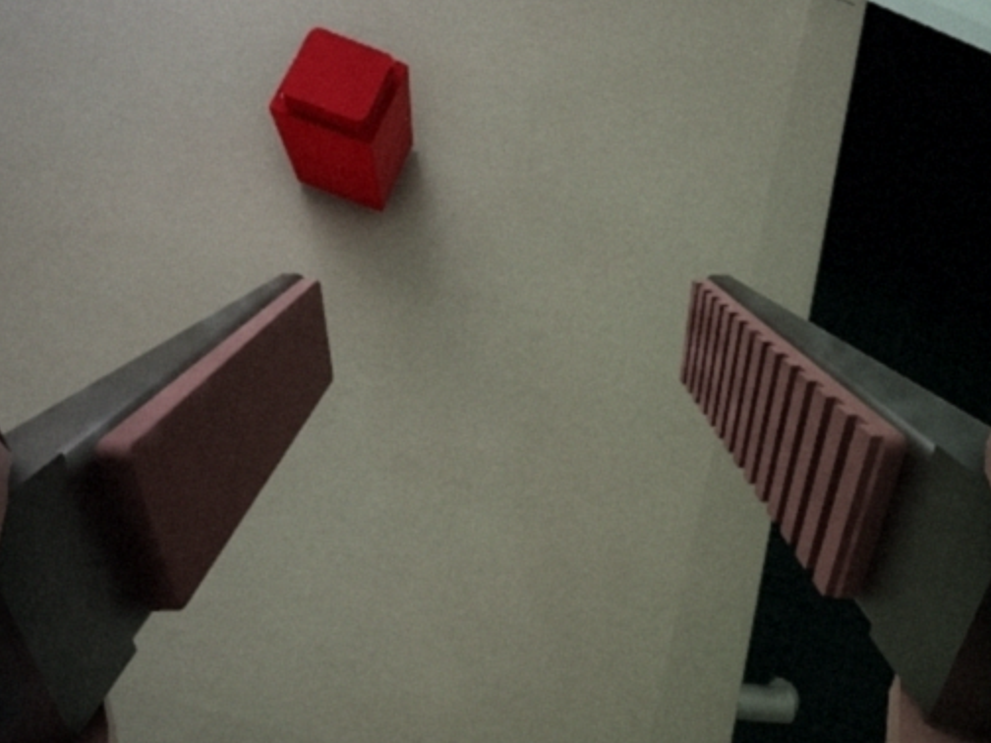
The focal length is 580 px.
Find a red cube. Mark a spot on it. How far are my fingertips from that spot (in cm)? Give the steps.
Where the fingertips would meet: pixel (507, 318), depth ≈ 11.2 cm
Red cube: pixel (364, 109), depth ≈ 17.0 cm
Ahead = object depth - fingertip depth = 17.0 - 11.2 = 5.8 cm
Right of the fingertips ≈ -4.4 cm
Down from the fingertips ≈ -6.8 cm
Distance = √(ahead² + right² + down²) = √(5.8² + (-4.4)² + (-6.8)²) = 10.0 cm
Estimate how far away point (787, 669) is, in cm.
99.1
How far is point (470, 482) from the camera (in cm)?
19.5
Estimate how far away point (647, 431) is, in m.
0.210
